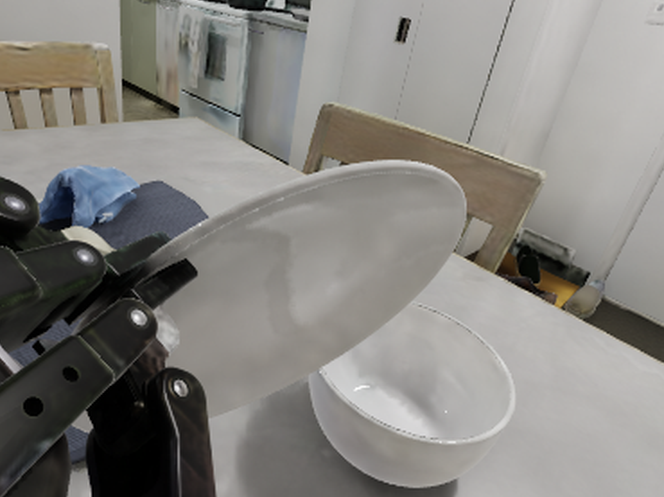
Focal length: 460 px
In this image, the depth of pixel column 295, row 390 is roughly forty-two centimetres.
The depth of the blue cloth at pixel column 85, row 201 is fifty-six centimetres.
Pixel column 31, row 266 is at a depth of nine centimetres.
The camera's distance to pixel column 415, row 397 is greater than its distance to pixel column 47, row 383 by thirty-five centimetres.
